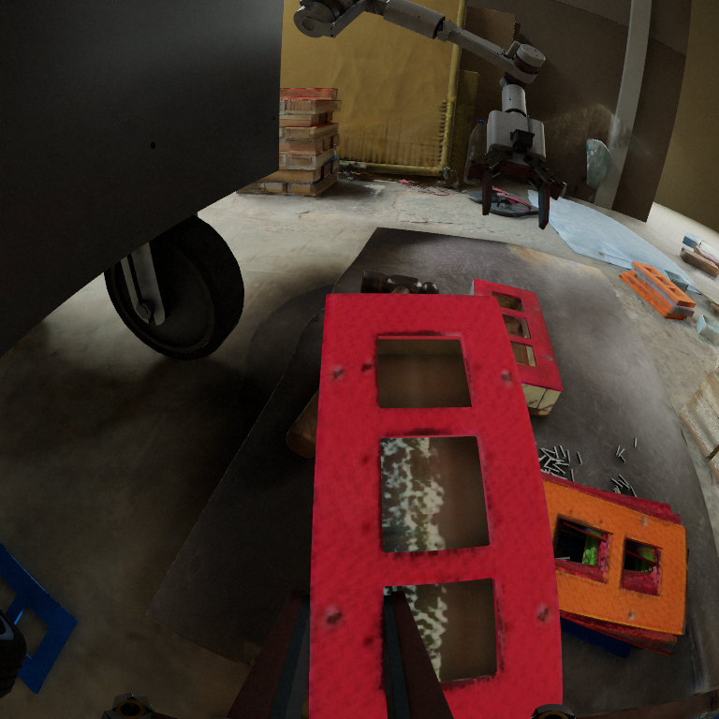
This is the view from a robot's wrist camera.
So how far away from us is the blue frame panel located at x=16, y=577 in this picture? Answer: Approx. 180 mm.
How far is the blue frame panel located at x=16, y=577 away from point x=468, y=518? Answer: Approx. 359 mm.
Camera-to-orange face plate located at x=607, y=605 range? Answer: Approx. 144 mm.
What depth would a depth sensor at the camera report for the red frame panel located at x=545, y=357? Answer: Approx. 325 mm.
Camera distance of point x=461, y=682? Answer: Approx. 80 mm.
Point x=416, y=433: less than 60 mm from camera? Reply YES or NO. Answer: NO.
Let me check the distance from the orange face plate located at x=607, y=605 to the red frame panel located at x=545, y=357. Answer: Approx. 232 mm.
